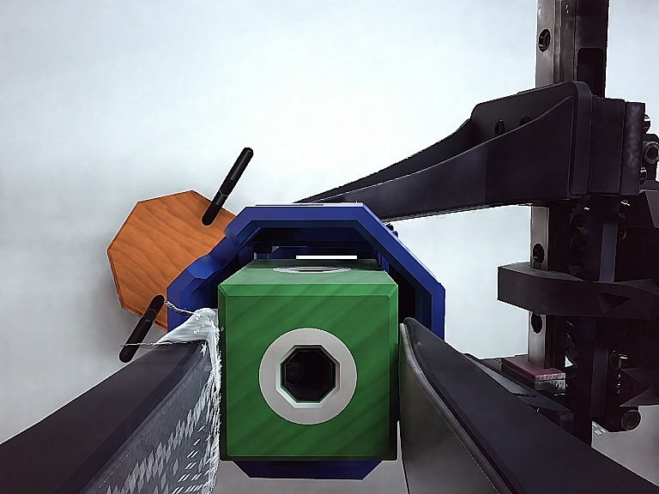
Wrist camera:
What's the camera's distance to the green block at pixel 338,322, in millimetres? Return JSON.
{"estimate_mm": 103}

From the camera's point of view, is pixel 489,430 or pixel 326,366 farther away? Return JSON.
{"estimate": "pixel 326,366"}

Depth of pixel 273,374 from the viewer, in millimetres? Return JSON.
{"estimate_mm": 103}

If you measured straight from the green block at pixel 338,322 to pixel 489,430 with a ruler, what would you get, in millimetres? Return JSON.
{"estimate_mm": 35}

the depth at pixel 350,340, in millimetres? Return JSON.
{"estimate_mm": 103}

